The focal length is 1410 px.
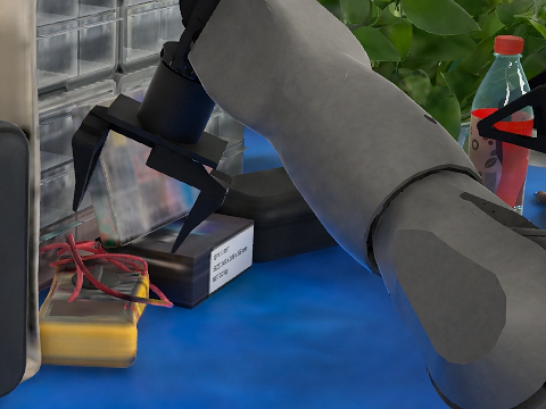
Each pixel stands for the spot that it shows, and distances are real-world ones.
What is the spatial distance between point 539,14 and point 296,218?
14.04 inches

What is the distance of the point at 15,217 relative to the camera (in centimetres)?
104.0

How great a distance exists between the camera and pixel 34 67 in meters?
1.078

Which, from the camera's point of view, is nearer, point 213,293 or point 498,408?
point 498,408

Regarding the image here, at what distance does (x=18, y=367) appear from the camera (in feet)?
3.523

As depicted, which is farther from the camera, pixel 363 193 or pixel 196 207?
pixel 196 207

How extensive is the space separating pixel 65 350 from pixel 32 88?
22.4cm

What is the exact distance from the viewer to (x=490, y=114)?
55.82 inches

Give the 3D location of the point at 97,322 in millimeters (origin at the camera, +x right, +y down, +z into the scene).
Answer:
(-144, 97, 1155)

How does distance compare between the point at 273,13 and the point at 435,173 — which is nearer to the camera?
the point at 435,173

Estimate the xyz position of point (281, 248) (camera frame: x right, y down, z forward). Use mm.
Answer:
(9, 45, 1452)

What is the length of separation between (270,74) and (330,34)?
6.0cm

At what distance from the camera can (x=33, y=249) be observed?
3.658ft

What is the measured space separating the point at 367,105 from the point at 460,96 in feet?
1.896

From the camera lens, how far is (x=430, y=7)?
151.1 cm

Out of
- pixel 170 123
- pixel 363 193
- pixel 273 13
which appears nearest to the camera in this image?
pixel 363 193

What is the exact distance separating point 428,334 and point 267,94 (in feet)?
0.852

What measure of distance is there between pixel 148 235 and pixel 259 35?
373mm

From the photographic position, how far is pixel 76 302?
1.194m

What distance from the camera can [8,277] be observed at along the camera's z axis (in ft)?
3.440

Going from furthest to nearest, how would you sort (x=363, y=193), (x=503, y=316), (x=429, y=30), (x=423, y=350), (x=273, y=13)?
1. (x=429, y=30)
2. (x=273, y=13)
3. (x=363, y=193)
4. (x=423, y=350)
5. (x=503, y=316)

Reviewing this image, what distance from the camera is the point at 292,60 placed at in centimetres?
100.0

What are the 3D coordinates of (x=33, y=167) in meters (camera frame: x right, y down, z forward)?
(-0.186, -0.029, 1.096)
